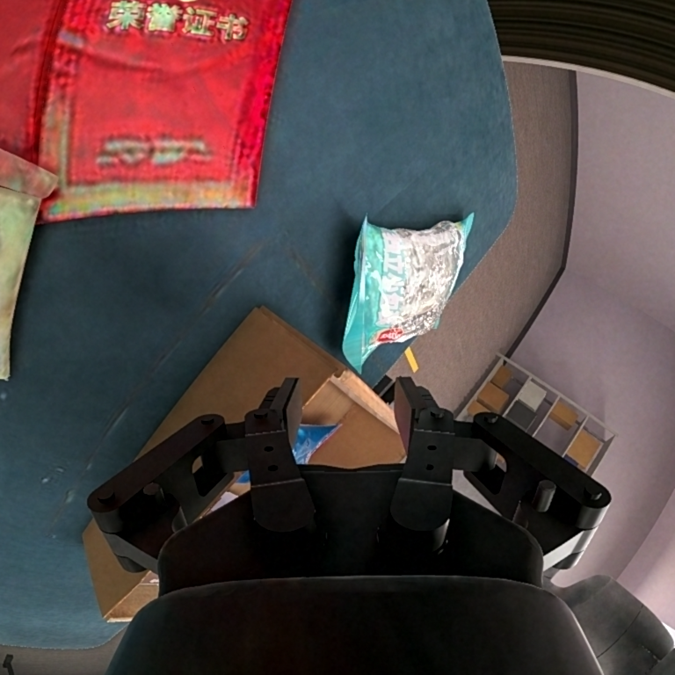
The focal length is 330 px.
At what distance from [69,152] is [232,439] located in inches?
7.42

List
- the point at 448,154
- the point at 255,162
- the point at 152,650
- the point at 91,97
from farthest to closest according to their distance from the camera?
the point at 448,154 → the point at 255,162 → the point at 91,97 → the point at 152,650

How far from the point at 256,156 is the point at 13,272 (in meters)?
0.179

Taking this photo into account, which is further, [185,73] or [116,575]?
[116,575]

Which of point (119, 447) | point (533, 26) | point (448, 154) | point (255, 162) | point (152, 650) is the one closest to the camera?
point (152, 650)

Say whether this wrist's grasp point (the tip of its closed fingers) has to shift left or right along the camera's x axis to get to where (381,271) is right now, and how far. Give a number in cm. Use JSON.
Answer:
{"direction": "right", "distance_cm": 3.7}

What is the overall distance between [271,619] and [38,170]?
0.725 feet

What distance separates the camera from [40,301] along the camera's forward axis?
0.157 metres

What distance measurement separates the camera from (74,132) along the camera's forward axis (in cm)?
12.0

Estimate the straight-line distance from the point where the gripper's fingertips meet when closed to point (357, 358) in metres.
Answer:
0.181

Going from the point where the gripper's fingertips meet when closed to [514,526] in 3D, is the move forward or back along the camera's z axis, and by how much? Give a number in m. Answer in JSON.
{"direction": "back", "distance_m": 0.096}

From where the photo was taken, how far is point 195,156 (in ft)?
0.591

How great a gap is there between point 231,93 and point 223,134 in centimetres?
3.0

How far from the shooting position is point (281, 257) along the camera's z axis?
0.275 meters

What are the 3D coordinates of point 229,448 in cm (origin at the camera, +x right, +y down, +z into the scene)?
(-3.7, 3.8, 10.5)

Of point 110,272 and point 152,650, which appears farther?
point 110,272

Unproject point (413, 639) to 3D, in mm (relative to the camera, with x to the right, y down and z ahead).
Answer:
(6, 25, 18)

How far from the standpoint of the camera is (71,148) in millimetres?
125

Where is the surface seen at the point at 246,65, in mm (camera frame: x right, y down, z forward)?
(-61, -183, 162)

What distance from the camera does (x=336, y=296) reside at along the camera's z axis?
0.343 meters

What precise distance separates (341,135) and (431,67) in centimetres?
14.6

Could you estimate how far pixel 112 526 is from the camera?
2.29 inches

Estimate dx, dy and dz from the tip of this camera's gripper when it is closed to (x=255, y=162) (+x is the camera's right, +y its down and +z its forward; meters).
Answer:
(-0.064, -0.156, 0.056)

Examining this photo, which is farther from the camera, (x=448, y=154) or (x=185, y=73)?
(x=448, y=154)

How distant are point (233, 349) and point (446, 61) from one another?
1.238 ft

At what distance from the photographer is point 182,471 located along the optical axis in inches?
3.31

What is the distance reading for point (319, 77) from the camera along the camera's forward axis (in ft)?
0.665
